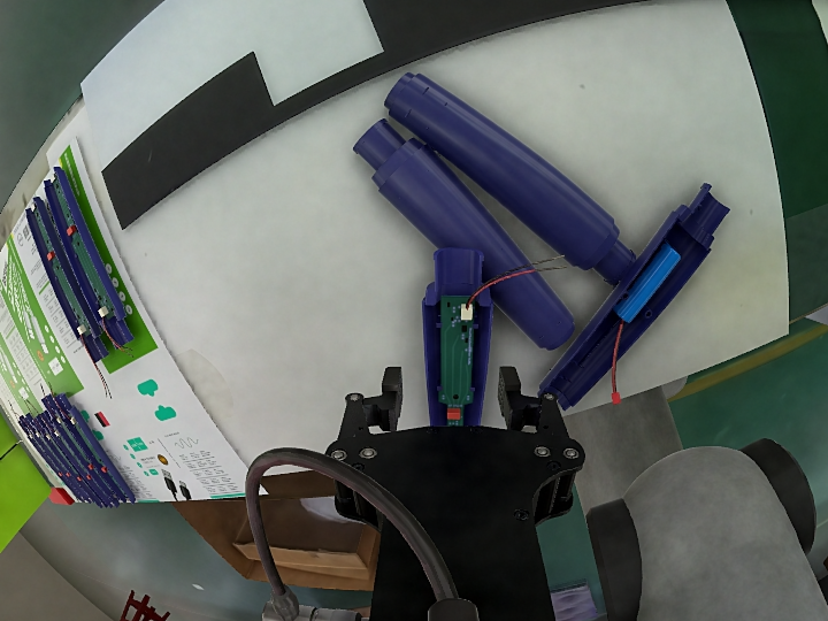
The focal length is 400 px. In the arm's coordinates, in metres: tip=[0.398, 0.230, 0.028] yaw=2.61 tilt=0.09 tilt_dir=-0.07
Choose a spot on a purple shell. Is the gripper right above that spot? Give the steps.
Purple shell: pixel (453, 301)
Going straight down, the gripper lands at: (455, 345)
Error right in the image ≈ -0.001 m
Error up in the image ≈ 0.028 m
Image right, in the arm's axes = (cos(yaw), sin(yaw)) = (cos(2.61), sin(2.61)) = (-0.862, 0.507)
Image up, in the arm's axes = (-sin(yaw), cos(yaw)) = (-0.507, -0.862)
Move = error right × image right + error up × image up = -0.001 × (-0.862, 0.507) + 0.028 × (-0.507, -0.862) = (-0.013, -0.025) m
New position = tip + move = (0.398, 0.230) + (-0.013, -0.025) = (0.385, 0.205) m
Length of the move = √((-0.013)² + (-0.025)²) = 0.028 m
Lined up (within 0.02 m)? 0.028 ≥ 0.02, so no
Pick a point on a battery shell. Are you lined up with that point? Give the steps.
Battery shell: pixel (573, 383)
Going straight down, the gripper lands at: (455, 345)
Error right in the image ≈ 0.079 m
Error up in the image ≈ -0.034 m
Image right, in the arm's axes = (cos(yaw), sin(yaw)) = (cos(2.61), sin(2.61)) = (-0.862, 0.507)
Image up, in the arm's axes = (-sin(yaw), cos(yaw)) = (-0.507, -0.862)
Move = error right × image right + error up × image up = 0.079 × (-0.862, 0.507) + (-0.034) × (-0.507, -0.862) = (-0.051, 0.069) m
New position = tip + move = (0.398, 0.230) + (-0.051, 0.069) = (0.347, 0.299) m
Length of the move = √((-0.051)² + 0.069²) = 0.086 m
Lined up (within 0.02 m)? 0.086 ≥ 0.02, so no
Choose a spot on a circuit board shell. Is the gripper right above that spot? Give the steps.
Circuit board shell: pixel (40, 223)
Going straight down, the gripper lands at: (455, 345)
Error right in the image ≈ -0.381 m
Error up in the image ≈ 0.094 m
Image right, in the arm's axes = (cos(yaw), sin(yaw)) = (cos(2.61), sin(2.61)) = (-0.862, 0.507)
Image up, in the arm's axes = (-sin(yaw), cos(yaw)) = (-0.507, -0.862)
Move = error right × image right + error up × image up = -0.381 × (-0.862, 0.507) + 0.094 × (-0.507, -0.862) = (0.281, -0.274) m
New position = tip + move = (0.398, 0.230) + (0.281, -0.274) = (0.679, -0.044) m
Length of the move = √(0.281² + (-0.274)²) = 0.392 m
Lined up (within 0.02 m)? 0.392 ≥ 0.02, so no
